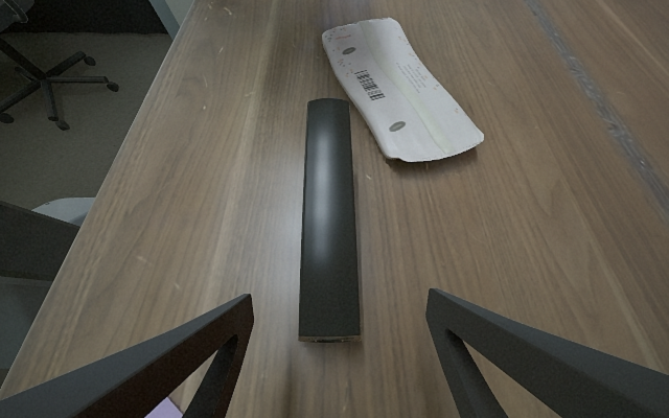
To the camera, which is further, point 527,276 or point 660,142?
point 660,142

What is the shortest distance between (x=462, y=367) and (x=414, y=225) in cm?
11.4

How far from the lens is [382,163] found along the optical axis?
19.8 centimetres

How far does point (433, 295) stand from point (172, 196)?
0.657 feet

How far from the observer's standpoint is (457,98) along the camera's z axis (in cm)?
23.1

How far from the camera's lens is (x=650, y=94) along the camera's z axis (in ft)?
0.774

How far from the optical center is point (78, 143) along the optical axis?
4.225 feet

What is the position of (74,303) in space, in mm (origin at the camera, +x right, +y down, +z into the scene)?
(-174, 63, 150)

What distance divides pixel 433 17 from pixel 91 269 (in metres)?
0.441

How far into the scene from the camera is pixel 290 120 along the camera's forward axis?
218mm

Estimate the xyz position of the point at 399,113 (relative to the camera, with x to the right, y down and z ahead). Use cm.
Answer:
(5.8, -8.5, 19.9)

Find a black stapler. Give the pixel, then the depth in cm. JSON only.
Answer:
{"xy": [331, 299], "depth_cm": 11.3}

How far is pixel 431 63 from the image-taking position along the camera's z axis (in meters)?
0.254

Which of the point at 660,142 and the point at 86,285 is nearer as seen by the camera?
the point at 86,285

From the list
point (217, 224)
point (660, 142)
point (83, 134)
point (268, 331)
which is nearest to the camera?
point (268, 331)

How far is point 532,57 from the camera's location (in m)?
0.259

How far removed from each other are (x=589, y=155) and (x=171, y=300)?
1.185ft

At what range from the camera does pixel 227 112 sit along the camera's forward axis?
0.727 ft
